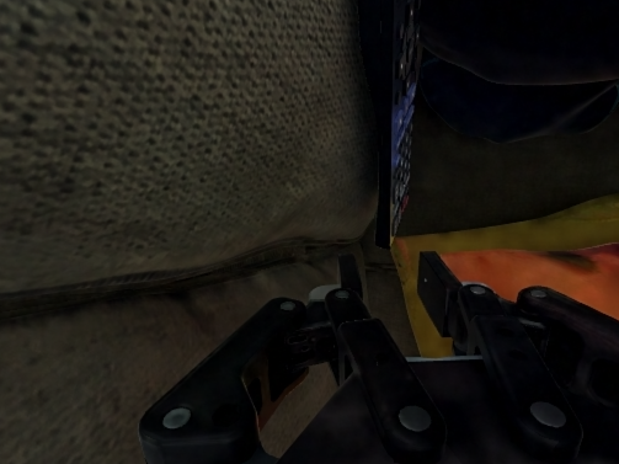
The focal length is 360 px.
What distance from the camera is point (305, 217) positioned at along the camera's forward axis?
20.2cm

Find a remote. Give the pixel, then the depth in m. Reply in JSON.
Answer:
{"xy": [395, 22], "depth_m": 0.137}

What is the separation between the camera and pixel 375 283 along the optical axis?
1.288ft

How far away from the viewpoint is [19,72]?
71 mm

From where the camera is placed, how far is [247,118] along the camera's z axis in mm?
119

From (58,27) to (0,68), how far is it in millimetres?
12

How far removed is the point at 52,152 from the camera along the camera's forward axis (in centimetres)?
8.3

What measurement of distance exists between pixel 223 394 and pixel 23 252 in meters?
0.064

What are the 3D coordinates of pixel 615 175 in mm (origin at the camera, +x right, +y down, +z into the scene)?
(287, -52, 319)

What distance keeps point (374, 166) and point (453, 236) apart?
105mm

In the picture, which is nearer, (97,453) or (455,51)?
(97,453)

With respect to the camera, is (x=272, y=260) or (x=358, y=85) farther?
(x=272, y=260)

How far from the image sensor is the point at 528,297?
112mm

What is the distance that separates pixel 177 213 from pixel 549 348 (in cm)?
13.4

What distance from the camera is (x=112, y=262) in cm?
12.2

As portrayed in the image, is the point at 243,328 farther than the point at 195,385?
Yes

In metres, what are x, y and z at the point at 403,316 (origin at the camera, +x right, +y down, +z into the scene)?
(0.104, 0.093, 0.384)

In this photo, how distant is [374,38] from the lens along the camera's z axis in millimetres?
141
